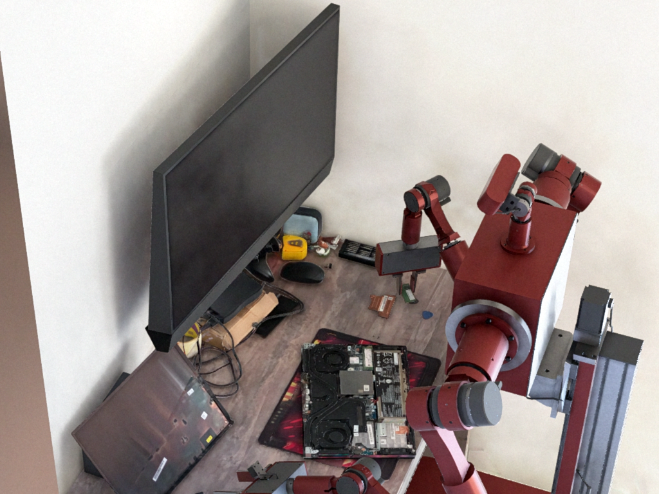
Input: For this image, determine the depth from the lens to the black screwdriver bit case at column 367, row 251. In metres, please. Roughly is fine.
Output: About 4.0 m
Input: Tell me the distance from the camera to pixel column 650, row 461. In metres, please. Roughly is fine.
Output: About 4.1 m
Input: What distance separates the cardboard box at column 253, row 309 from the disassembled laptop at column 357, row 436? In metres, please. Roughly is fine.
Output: About 0.5 m
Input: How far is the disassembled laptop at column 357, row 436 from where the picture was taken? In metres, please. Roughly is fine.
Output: About 3.4 m
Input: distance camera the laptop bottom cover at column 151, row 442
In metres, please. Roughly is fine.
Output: About 3.3 m
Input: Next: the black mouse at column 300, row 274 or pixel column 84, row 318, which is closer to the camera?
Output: Pixel column 84, row 318
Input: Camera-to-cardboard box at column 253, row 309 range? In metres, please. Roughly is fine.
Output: About 3.7 m
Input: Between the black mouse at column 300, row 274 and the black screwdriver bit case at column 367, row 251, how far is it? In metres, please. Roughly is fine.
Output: About 0.2 m
